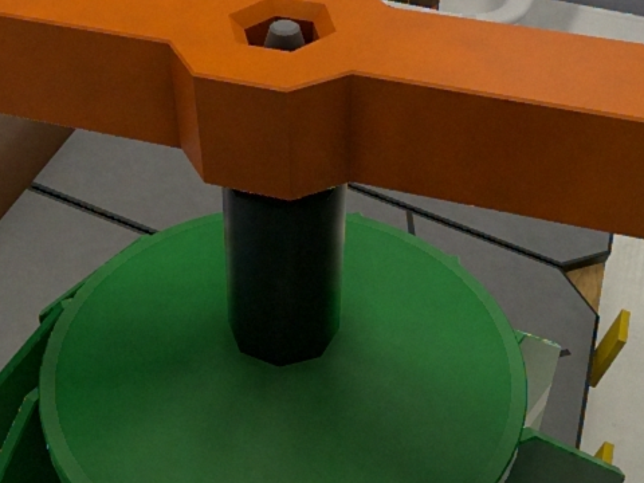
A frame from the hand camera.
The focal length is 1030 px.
Q1. Under 0.079 metres from the camera, the spot at 420,434?
Options: No | Yes
A1. No

Q2. Tell me the distance from the viewpoint to the spot at 485,314.
Options: 0.15 metres | 0.08 metres
A2. 0.15 metres

Q3. Is the spot at 179,281 at a shallower depth than the spot at 460,480?
Options: No | Yes
A3. No

Q4. What's the depth to the spot at 467,412?
Options: 0.66 metres | 1.45 metres | 0.14 metres | 0.30 metres
A4. 0.14 metres

Q5. Relative to the camera, is the spot at 521,15 nearer than the spot at 513,438?
Options: Yes | No
A5. No

